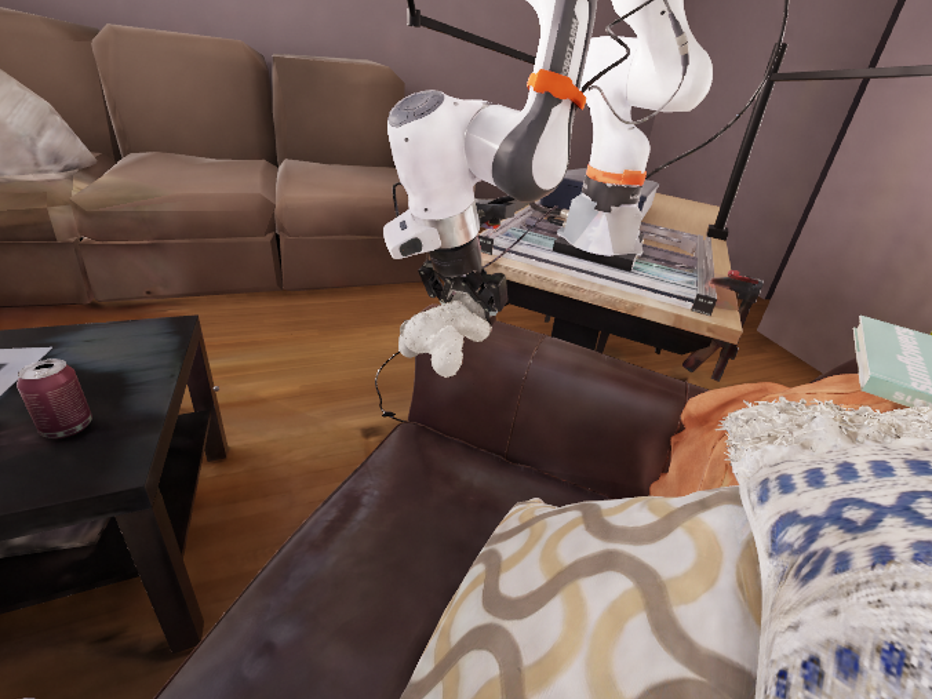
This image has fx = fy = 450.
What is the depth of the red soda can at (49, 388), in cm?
72.2
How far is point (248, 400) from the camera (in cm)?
152.1
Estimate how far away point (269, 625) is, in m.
0.531
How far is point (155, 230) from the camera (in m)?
1.850
